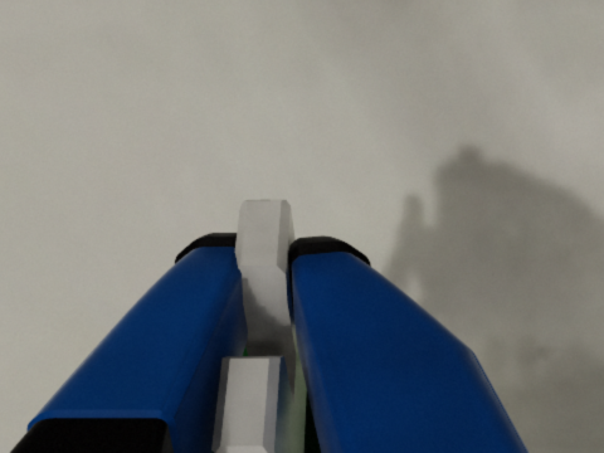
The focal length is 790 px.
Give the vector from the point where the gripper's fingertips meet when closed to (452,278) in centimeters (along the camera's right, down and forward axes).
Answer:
(3.6, 1.3, 13.9)

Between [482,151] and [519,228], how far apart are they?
2.5cm

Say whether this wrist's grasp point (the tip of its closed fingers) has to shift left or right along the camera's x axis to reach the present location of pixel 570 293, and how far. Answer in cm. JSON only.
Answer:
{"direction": "right", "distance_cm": 6.9}

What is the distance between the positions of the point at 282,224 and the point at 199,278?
0.01 metres

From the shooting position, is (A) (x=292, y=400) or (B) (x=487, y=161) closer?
(A) (x=292, y=400)

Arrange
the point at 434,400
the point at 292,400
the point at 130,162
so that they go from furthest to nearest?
the point at 130,162, the point at 292,400, the point at 434,400

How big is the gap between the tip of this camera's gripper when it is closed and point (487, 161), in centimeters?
12.6

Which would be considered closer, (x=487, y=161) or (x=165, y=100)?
(x=487, y=161)

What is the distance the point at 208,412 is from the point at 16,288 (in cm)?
23.4

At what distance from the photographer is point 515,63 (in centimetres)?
19.9

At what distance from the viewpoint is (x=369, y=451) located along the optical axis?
65 mm

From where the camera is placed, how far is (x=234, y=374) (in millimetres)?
80

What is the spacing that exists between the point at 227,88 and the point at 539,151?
8.9 cm

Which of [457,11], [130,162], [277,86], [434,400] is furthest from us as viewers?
[130,162]

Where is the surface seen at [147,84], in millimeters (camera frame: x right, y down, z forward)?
(-45, -42, 235)

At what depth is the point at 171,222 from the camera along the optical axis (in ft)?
0.85

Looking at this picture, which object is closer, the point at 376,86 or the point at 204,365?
the point at 204,365

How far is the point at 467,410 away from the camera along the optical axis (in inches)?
2.68

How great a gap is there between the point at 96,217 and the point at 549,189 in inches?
5.73

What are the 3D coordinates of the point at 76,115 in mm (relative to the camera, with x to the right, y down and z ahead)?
(-70, -34, 248)

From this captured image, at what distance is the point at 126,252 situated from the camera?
27.0 cm

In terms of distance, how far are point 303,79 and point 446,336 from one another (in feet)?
0.50

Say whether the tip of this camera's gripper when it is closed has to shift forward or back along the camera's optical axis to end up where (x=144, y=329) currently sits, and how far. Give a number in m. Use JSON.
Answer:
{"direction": "back", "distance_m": 0.020}

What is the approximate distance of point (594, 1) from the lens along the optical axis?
0.19 metres

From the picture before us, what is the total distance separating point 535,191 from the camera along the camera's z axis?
21.5 centimetres

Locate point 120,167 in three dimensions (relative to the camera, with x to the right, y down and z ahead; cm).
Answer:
(-5.7, -1.8, 25.3)

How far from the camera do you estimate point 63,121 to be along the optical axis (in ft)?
0.82
